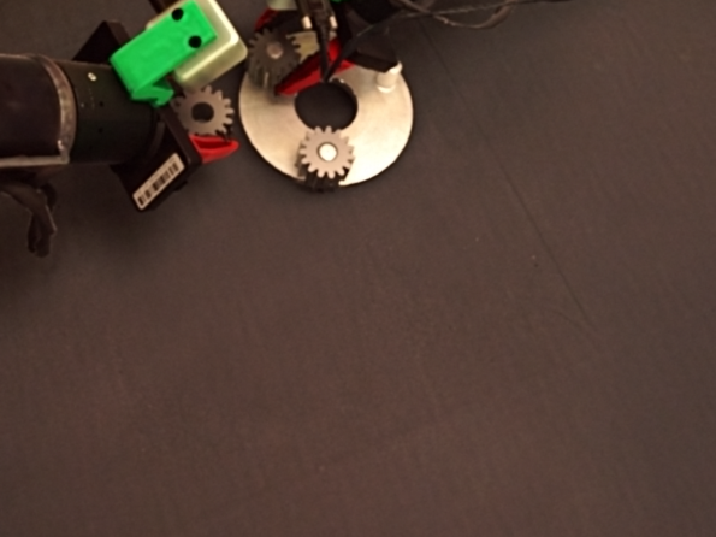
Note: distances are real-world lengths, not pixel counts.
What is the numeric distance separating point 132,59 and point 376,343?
0.895 feet

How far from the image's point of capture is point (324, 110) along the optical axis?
0.624 meters

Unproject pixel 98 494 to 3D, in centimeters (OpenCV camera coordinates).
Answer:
(-17.1, 14.7, 50.6)

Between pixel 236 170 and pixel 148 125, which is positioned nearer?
pixel 148 125

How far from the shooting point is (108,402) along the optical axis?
20.61 inches

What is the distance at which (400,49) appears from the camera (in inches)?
25.79

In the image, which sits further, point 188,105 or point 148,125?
point 188,105

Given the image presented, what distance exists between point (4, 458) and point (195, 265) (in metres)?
0.183

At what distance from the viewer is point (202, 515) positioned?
20.36 inches

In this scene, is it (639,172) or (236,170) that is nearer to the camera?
(236,170)

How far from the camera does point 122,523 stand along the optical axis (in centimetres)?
50.5

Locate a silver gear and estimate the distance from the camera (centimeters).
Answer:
(306, 157), 57.4 centimeters

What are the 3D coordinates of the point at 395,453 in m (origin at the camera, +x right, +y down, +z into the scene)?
(0.022, 0.124, 0.557)

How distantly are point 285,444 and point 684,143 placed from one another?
1.334 ft

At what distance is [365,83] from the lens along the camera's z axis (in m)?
0.629

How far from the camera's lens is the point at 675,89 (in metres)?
0.697

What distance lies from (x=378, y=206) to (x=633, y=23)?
0.293 m

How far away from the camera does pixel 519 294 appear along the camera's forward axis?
2.007 feet
